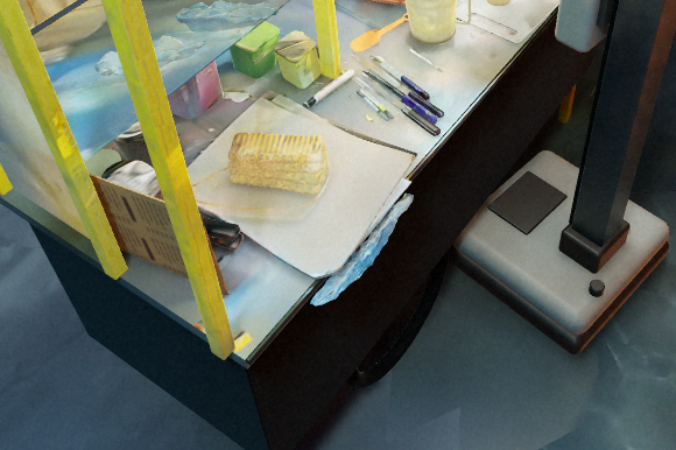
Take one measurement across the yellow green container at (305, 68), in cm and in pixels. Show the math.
Actual size ≈ 8.6 cm
Opposite edges: (282, 72), (319, 63)
Size in pixels = √((319 - 282)² + (72 - 63)²) = 38 px
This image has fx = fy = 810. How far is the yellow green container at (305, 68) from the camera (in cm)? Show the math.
Distance from the camera = focal length · actual size / size in pixels = 810 · 8.6 / 38 = 183.3 cm
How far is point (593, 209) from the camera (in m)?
2.13
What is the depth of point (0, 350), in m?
2.42
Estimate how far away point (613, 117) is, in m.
1.91
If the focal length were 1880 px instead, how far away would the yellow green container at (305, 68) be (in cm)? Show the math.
Distance from the camera = focal length · actual size / size in pixels = 1880 · 8.6 / 38 = 425.5 cm
